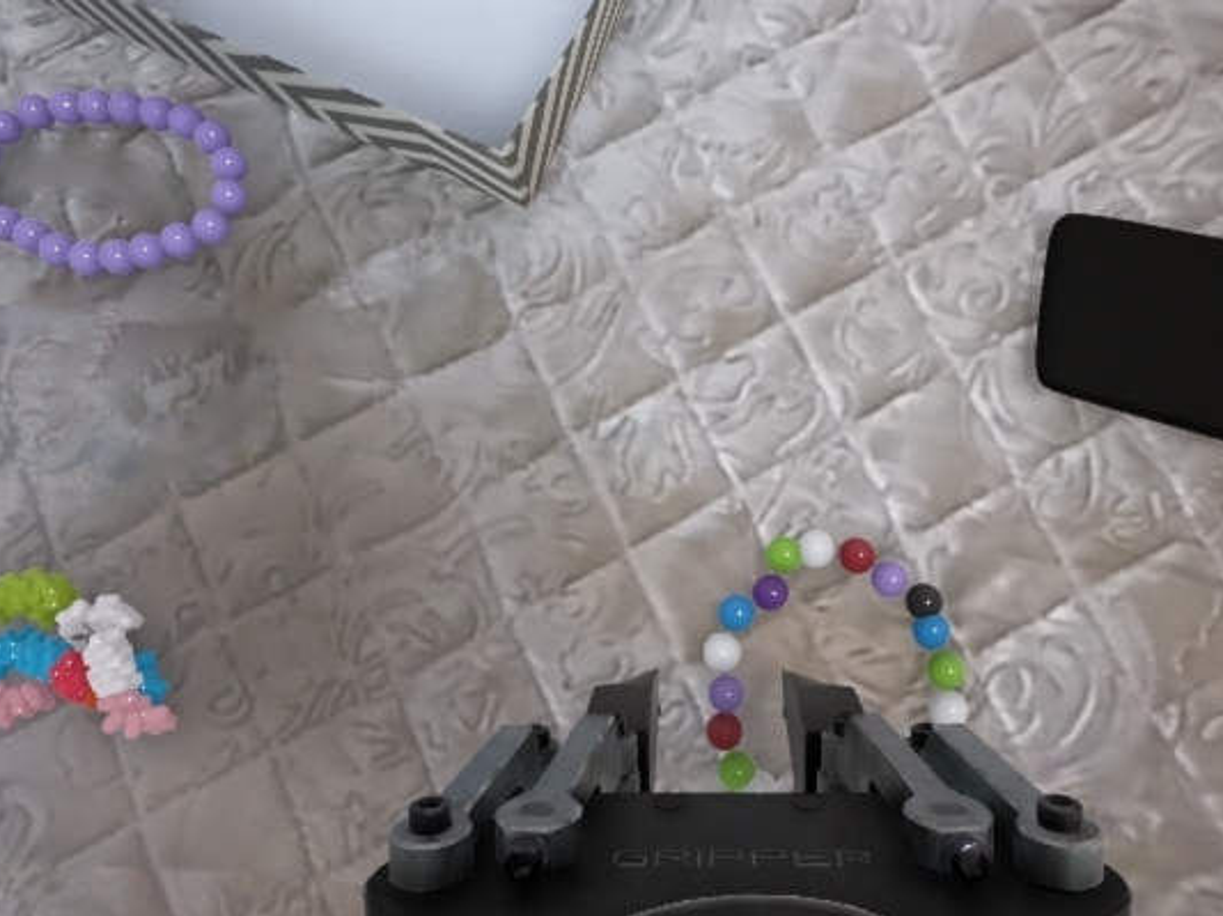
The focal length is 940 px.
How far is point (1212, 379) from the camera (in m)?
0.242
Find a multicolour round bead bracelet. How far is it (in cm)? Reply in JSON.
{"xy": [739, 777], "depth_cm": 23.2}
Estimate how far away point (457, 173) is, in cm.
26.0
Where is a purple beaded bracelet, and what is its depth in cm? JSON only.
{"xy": [10, 132], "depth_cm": 26.7}
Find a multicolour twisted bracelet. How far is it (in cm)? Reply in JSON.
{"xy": [120, 685], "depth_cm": 23.0}
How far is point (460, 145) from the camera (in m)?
0.236
